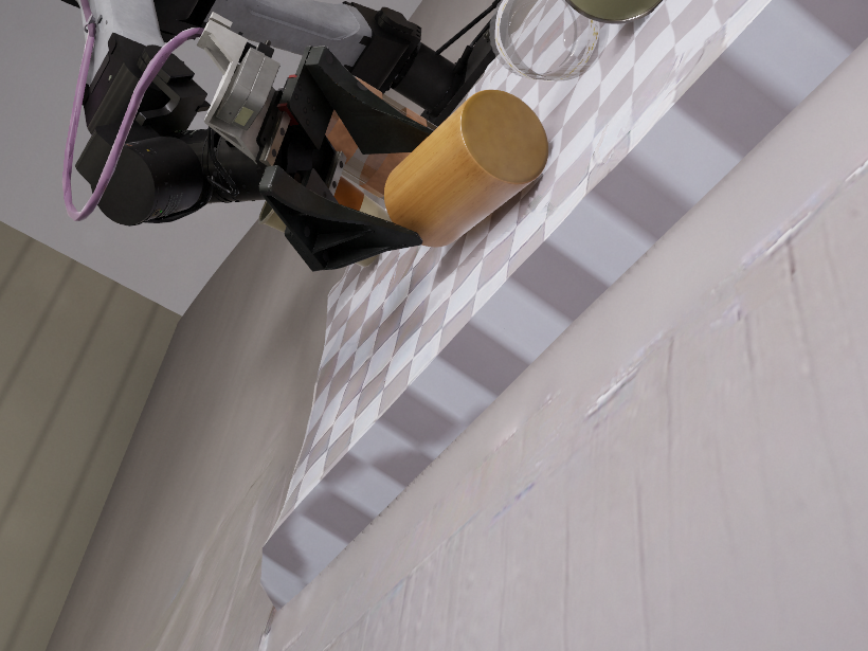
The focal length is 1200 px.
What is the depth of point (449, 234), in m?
0.882
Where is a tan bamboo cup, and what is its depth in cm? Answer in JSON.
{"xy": [471, 168], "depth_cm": 80.4}
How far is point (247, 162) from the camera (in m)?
0.884
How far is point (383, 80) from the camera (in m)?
1.343
